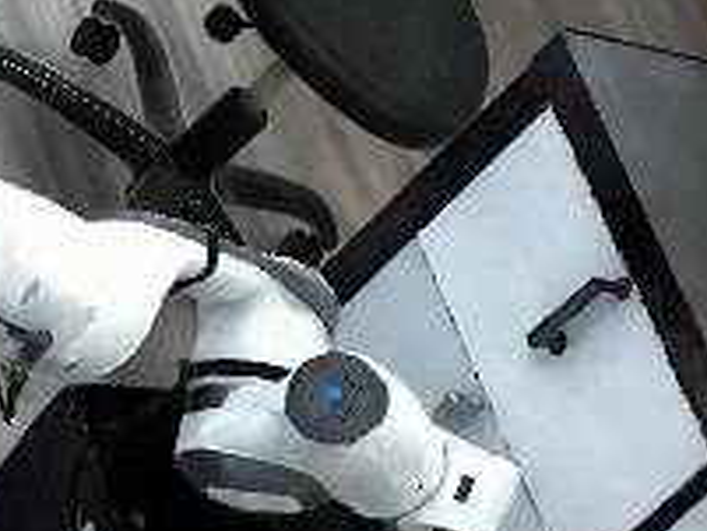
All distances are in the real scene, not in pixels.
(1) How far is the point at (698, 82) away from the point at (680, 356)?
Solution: Looks like 0.30m.
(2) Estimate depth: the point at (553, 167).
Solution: 4.48m from the camera.
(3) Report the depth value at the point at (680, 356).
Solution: About 4.35m from the camera.
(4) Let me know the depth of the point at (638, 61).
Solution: Its depth is about 4.53m.
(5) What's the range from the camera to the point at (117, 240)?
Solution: 4.03m from the camera.
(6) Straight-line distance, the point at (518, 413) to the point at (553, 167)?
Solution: About 0.19m, straight-line.
